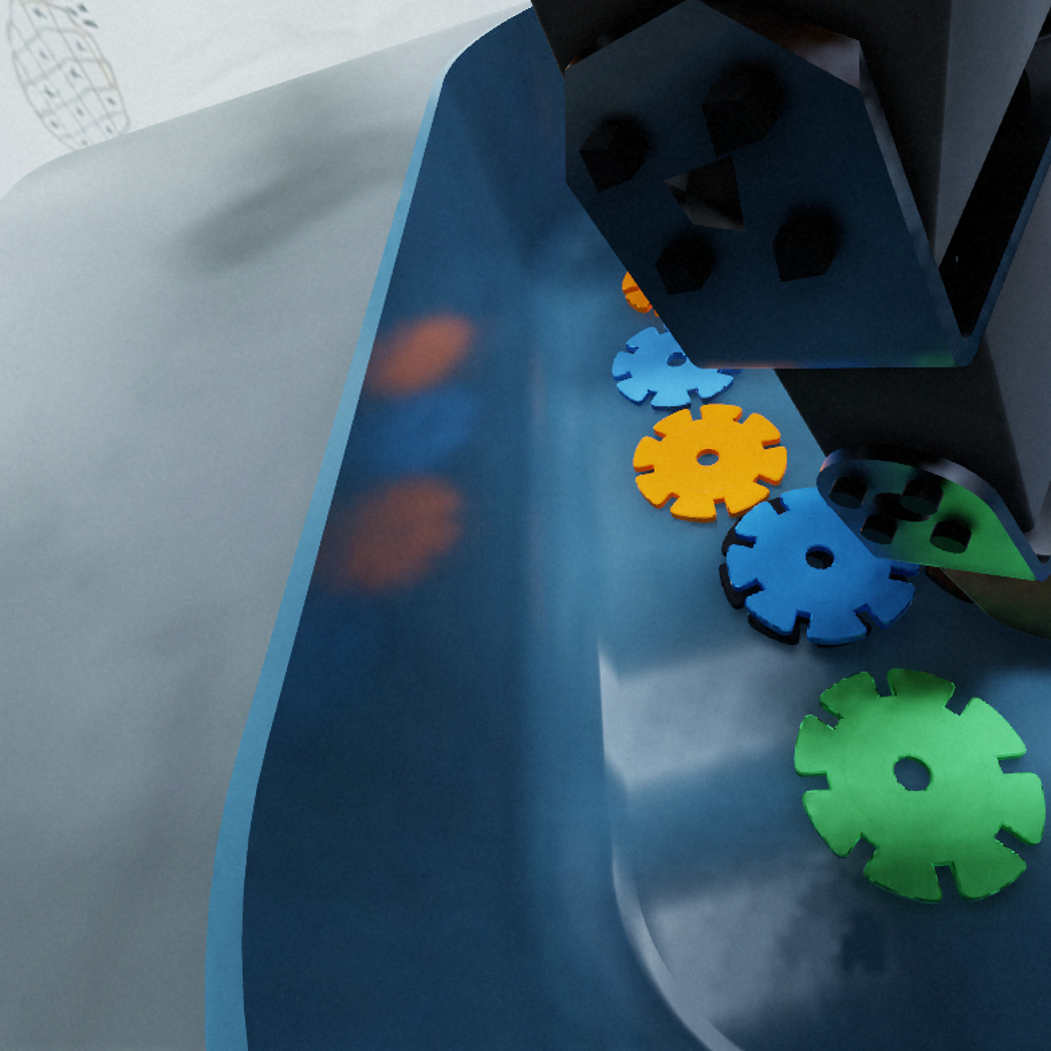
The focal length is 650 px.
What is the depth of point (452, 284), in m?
0.117
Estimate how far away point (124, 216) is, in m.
0.329
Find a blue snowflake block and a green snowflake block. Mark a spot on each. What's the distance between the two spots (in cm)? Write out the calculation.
Blue snowflake block: at (859, 575), depth ≈ 11.0 cm
Green snowflake block: at (975, 784), depth ≈ 9.0 cm
Offset across the image ≈ 2.8 cm
Depth offset = 11.0 - 9.0 = 2.0 cm
Distance = sqrt(offset across the image^2 + depth offset^2) = sqrt(2.8^2 + 2.0^2) = 3.4 cm
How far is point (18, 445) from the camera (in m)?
0.215
